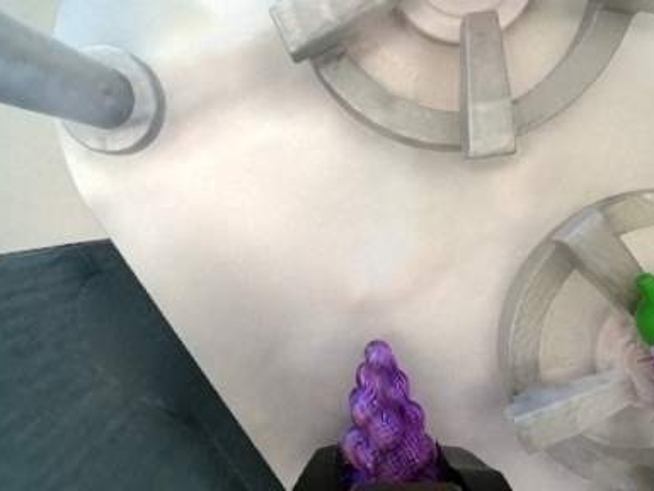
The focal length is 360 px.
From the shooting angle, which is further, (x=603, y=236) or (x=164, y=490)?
(x=164, y=490)

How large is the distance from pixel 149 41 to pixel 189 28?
0.056 ft

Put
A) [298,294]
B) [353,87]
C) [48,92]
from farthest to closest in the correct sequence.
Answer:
1. [298,294]
2. [353,87]
3. [48,92]

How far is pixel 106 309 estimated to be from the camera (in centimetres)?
22.1

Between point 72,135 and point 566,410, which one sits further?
point 72,135

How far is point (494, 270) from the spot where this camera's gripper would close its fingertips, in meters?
0.092

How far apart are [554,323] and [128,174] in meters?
0.190

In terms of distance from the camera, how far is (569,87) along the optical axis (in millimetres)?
126

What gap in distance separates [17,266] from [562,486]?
0.274m

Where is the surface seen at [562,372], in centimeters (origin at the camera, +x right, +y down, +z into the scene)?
(10.4, 5.6, 14.9)

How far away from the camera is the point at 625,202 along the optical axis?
0.422 feet

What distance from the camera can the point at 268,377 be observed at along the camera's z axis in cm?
16.5

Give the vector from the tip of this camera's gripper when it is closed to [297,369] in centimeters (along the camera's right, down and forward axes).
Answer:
(-3.8, -3.5, 1.7)

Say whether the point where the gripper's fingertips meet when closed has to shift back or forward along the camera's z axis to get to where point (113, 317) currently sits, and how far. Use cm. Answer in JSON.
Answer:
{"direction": "forward", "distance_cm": 7.5}

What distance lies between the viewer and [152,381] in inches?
8.66

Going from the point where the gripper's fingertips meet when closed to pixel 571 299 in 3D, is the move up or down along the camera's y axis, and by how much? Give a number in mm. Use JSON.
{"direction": "up", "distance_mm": 67}

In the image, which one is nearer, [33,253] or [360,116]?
[360,116]

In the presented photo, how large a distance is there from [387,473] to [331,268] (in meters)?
0.077

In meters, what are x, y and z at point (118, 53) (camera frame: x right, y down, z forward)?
(-0.078, -0.073, 0.148)

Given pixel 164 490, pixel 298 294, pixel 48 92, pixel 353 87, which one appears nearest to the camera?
pixel 48 92

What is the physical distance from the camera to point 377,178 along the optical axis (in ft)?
0.488

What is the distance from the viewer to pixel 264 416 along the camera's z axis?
16.8 centimetres

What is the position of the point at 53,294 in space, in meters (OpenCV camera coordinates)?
(-0.134, 0.024, 0.196)

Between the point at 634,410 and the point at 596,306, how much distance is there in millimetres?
52

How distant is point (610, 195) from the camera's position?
0.457 ft

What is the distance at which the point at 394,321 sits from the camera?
15.6 centimetres

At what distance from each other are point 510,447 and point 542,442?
0.033 meters
